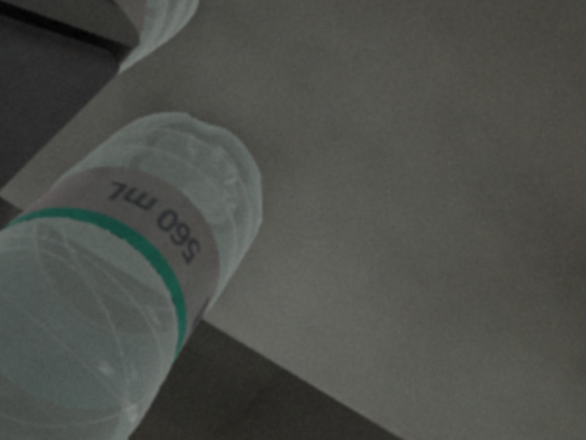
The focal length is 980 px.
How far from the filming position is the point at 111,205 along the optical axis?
0.922 feet

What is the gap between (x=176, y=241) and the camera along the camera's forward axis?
0.286 m

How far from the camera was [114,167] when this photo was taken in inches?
11.97

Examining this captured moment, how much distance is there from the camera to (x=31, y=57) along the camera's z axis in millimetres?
91

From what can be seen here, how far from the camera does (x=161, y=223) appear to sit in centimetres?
28.6

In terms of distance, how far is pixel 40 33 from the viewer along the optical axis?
0.300 ft

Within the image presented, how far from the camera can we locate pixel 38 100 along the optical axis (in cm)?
9.8

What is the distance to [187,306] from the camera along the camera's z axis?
0.283m
